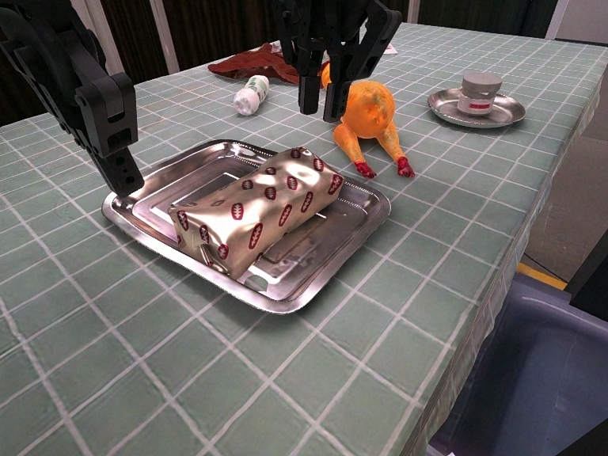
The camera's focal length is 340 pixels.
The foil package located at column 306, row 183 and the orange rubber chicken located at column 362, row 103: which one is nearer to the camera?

That's the foil package.

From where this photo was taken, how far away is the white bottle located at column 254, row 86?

About 0.545 m from the camera.

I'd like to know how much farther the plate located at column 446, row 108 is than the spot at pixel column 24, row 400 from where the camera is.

About 0.323 m.

